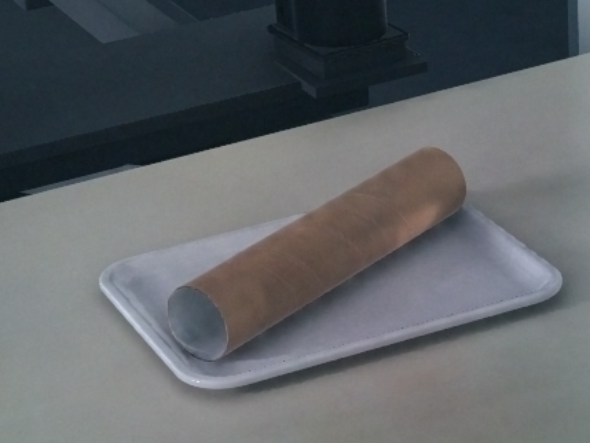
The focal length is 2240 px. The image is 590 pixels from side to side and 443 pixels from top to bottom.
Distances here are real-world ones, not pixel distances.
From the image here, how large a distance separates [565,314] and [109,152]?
0.452 m

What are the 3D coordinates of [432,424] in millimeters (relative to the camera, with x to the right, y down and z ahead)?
(79, 117, 1292)

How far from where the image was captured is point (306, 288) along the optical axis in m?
1.402

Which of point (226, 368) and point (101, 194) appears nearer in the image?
point (226, 368)

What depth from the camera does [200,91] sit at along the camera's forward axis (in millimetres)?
1716

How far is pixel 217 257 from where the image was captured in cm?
150.5

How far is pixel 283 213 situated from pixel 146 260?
12.4cm

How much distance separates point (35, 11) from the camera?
7.121 feet

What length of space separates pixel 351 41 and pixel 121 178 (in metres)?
0.210

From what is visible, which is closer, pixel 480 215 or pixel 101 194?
pixel 480 215

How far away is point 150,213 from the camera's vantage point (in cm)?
158.7

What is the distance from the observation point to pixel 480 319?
55.30 inches

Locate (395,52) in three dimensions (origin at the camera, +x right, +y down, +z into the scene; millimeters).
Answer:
(78, -130, 1731)

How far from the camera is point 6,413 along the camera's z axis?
1.340 m

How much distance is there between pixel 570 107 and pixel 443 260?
0.915 feet

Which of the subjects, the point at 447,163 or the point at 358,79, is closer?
the point at 447,163

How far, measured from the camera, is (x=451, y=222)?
60.16 inches

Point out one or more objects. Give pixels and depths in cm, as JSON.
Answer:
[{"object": "brown cardboard tube", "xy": [241, 307], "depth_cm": 135.9}]
